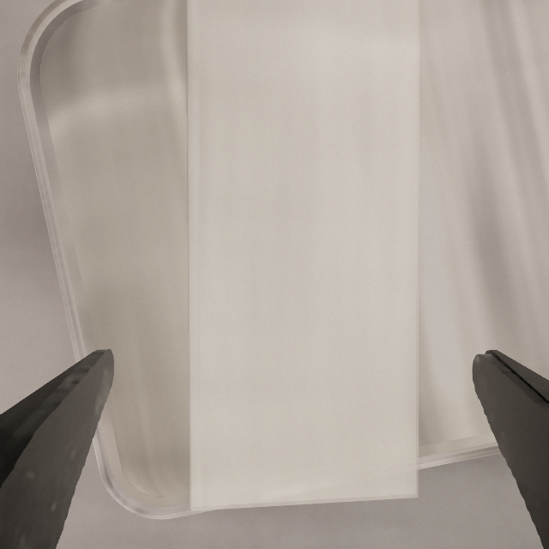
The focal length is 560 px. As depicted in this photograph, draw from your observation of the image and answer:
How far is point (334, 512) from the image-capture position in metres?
0.229

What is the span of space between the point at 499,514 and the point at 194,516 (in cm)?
12.5

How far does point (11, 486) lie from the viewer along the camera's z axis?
2.62 inches

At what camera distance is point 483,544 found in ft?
0.753

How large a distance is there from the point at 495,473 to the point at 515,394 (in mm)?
161

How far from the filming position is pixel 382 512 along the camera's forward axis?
22.9 centimetres

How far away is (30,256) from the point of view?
22.5 centimetres

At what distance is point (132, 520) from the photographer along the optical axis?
22.9 cm

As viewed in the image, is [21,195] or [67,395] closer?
[67,395]

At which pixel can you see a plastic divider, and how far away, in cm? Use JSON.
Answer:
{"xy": [316, 278], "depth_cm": 13.0}

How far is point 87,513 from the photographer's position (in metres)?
0.229

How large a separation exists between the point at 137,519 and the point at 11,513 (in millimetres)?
179

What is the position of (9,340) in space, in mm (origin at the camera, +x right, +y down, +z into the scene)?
(-107, 27, 227)

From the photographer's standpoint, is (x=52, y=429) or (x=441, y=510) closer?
(x=52, y=429)

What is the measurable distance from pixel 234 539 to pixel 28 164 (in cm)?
17.3

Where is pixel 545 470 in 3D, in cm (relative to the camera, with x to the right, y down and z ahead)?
(3.8, 2.8, 7.9)

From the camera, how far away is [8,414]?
0.259 ft
